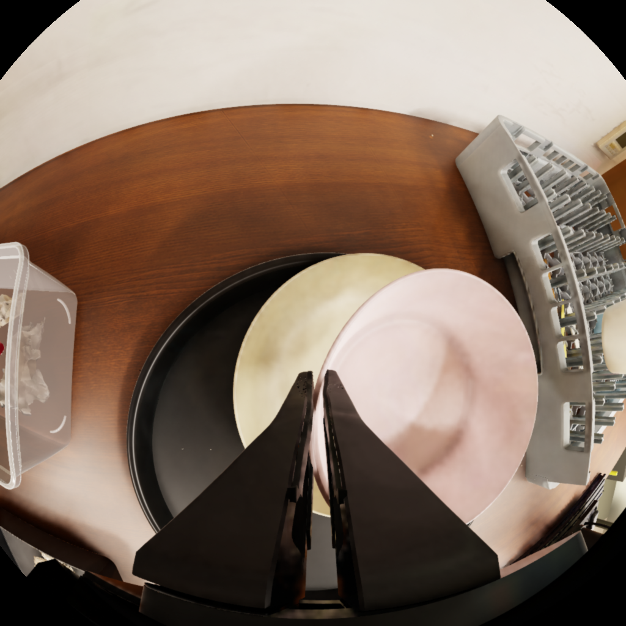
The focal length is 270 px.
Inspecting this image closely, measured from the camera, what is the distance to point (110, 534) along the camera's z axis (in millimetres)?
154

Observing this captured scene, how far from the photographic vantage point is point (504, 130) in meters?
0.21

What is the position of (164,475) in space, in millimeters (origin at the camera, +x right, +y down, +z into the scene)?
(-130, 142, 180)

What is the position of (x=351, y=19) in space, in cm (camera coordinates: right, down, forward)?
(4.1, -31.3, 16.1)

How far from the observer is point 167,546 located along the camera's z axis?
0.02m

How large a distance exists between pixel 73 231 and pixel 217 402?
0.25m

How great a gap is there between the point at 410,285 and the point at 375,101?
34.8 cm

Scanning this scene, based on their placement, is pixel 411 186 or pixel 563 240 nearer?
pixel 563 240

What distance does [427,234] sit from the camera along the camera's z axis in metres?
0.27

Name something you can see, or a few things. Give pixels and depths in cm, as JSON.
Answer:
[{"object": "grey dishwasher rack", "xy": [499, 203], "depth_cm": 25.7}]

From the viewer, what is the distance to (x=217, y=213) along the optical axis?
238mm

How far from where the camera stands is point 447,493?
0.346 feet

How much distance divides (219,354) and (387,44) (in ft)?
1.27

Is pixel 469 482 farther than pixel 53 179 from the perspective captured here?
No

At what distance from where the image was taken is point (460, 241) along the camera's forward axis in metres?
0.28

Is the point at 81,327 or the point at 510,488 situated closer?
the point at 81,327

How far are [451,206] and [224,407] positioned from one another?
13.24 inches

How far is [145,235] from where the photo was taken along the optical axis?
22.2cm
